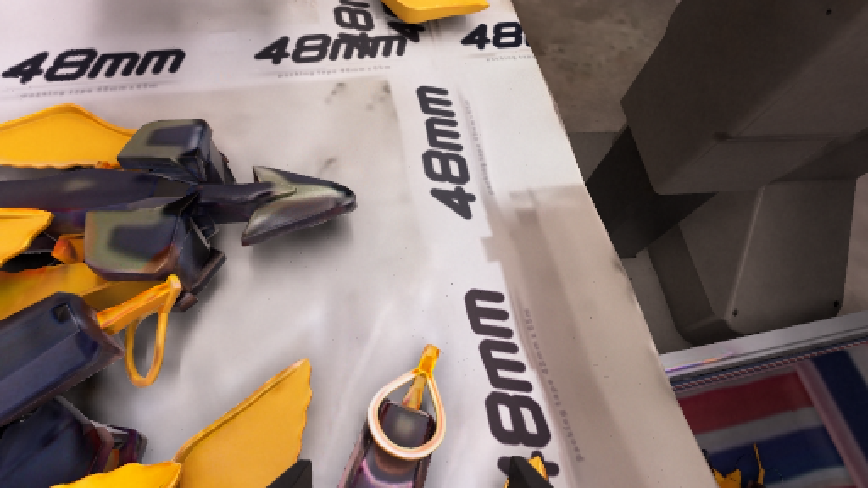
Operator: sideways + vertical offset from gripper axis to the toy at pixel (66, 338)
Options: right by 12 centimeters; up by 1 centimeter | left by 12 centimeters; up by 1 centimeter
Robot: left by 12 centimeters; up by 1 centimeter
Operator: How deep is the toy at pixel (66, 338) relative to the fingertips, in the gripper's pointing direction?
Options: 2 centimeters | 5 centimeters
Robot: 5 centimeters
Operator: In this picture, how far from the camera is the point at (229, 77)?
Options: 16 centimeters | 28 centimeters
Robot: 28 centimeters
